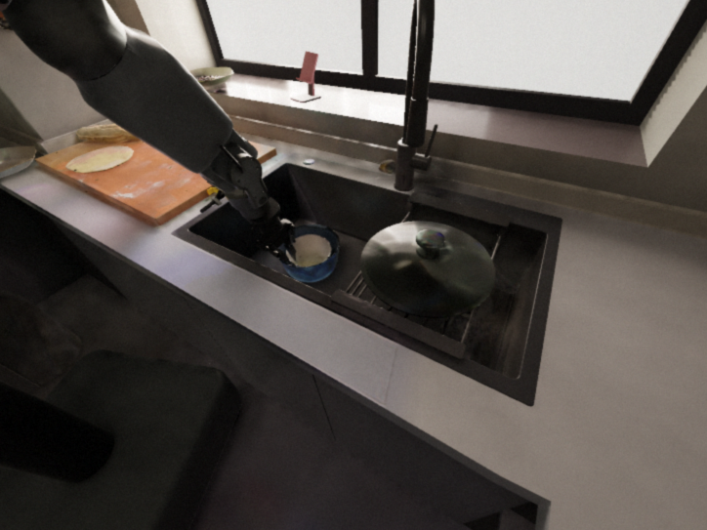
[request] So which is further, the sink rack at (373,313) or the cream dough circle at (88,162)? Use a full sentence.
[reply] Between the sink rack at (373,313) and the cream dough circle at (88,162), the one lying at greater depth is the cream dough circle.
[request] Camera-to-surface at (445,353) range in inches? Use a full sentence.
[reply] In camera coordinates, the surface at (445,353) has a depth of 17.1in.
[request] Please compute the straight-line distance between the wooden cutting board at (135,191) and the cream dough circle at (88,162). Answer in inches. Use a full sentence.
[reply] A string stretched from the wooden cutting board at (135,191) to the cream dough circle at (88,162) would measure 11.2in.
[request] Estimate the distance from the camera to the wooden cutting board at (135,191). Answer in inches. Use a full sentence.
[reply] The estimated depth of the wooden cutting board at (135,191) from the camera is 30.0in.
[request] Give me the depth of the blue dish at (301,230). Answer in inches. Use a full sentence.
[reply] Seen from the camera, the blue dish at (301,230) lies at a depth of 33.2in.
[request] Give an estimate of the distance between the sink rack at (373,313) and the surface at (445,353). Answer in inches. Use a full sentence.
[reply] The sink rack at (373,313) and the surface at (445,353) are 4.9in apart.
